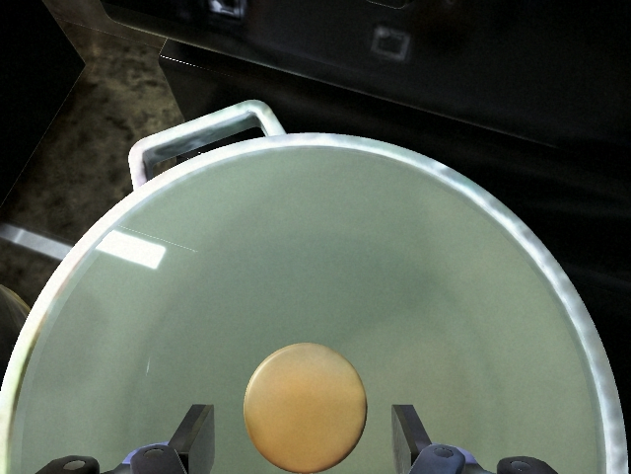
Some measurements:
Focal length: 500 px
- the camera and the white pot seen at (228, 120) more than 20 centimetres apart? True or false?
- True.
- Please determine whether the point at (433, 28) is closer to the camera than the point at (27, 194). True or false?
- True.
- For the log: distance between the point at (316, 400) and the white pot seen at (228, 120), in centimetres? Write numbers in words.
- Fifteen centimetres.
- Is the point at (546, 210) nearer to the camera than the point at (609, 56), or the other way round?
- The point at (609, 56).
